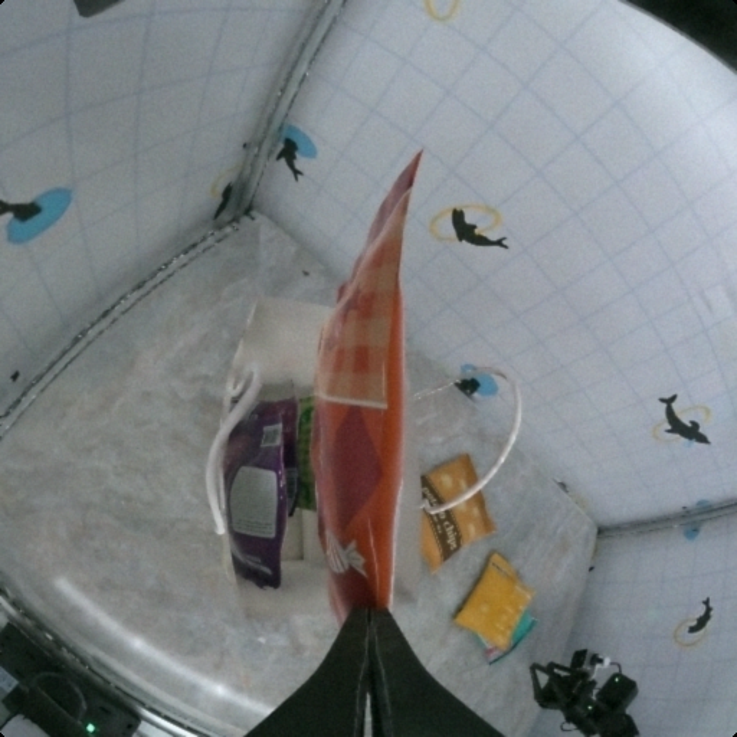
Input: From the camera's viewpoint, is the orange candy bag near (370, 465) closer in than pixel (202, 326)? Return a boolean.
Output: true
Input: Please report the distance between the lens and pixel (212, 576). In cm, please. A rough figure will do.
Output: 36
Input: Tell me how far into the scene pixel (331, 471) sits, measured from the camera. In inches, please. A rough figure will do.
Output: 3
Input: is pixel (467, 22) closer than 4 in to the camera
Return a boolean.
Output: false
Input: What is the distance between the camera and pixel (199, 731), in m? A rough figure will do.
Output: 0.26
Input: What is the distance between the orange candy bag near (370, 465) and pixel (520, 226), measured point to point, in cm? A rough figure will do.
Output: 46
